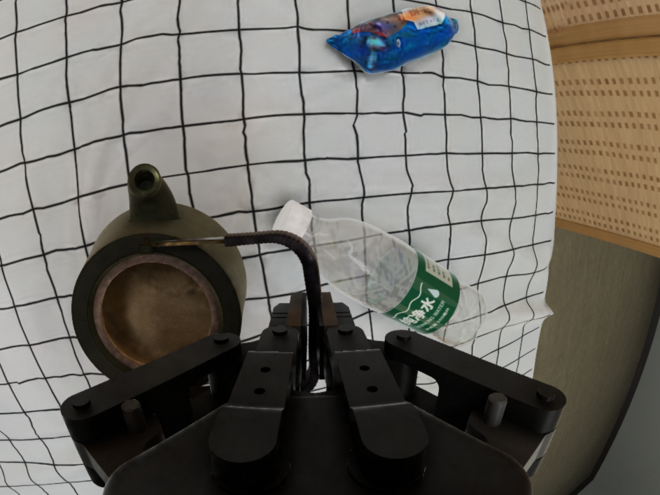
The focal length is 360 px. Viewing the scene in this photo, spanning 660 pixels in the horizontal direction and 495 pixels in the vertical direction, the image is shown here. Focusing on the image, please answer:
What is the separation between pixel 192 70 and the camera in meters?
0.238

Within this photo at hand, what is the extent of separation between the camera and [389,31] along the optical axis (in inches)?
9.55

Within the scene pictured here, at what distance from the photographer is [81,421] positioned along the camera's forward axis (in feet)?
0.200

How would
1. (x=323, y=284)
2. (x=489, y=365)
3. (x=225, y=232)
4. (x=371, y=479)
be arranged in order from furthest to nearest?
(x=323, y=284) → (x=225, y=232) → (x=489, y=365) → (x=371, y=479)

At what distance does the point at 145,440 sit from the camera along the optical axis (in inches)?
2.67

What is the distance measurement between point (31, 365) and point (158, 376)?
0.946ft

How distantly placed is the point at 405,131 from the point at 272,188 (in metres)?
0.132

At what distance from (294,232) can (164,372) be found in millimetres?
175

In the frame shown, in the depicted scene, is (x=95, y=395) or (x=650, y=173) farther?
(x=650, y=173)

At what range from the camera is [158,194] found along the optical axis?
14.7cm

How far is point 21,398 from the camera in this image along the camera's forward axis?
0.786 feet

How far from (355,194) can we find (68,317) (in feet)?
0.885

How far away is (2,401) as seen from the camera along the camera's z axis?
0.232 m

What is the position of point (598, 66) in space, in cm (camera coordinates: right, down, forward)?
(48.4, -31.9, 46.3)

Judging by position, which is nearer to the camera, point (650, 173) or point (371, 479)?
point (371, 479)

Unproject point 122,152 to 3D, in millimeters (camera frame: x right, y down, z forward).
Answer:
(-156, -73, 235)

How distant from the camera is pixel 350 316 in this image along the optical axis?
0.138 metres
